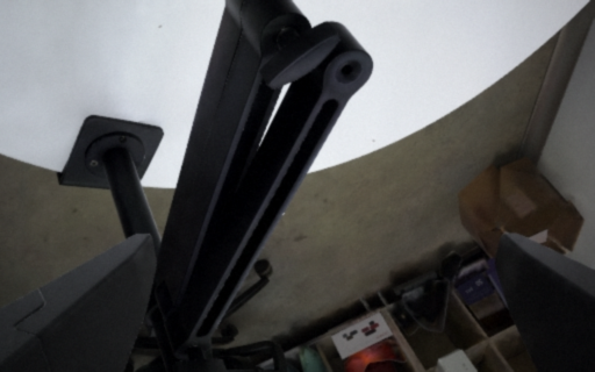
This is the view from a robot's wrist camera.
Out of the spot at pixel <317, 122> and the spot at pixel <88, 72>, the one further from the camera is the spot at pixel <88, 72>.
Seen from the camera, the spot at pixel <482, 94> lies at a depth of 1.990m.
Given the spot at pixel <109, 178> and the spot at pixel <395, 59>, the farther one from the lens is the spot at pixel <395, 59>.
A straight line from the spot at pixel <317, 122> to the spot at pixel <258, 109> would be 0.034m long.
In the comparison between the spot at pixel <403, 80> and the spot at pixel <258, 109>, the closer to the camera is the spot at pixel <258, 109>.
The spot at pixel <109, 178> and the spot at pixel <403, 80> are 0.343m apart.
